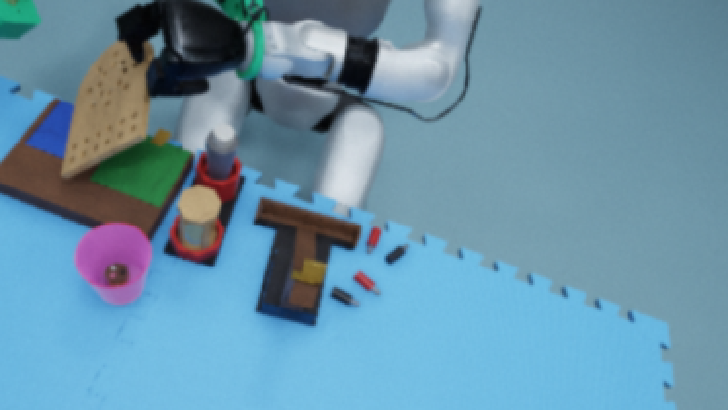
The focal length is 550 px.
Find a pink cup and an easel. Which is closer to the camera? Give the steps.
Pink cup: pixel (98, 248), depth ≈ 60.0 cm
Easel: pixel (291, 225), depth ≈ 72.0 cm
Compare the depths: 60.0 < 72.0
Closer to the camera: pink cup
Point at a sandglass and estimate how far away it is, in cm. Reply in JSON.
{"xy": [198, 233], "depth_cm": 64.6}
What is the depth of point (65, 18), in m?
1.255
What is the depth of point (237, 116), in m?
0.852
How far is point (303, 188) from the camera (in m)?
1.197
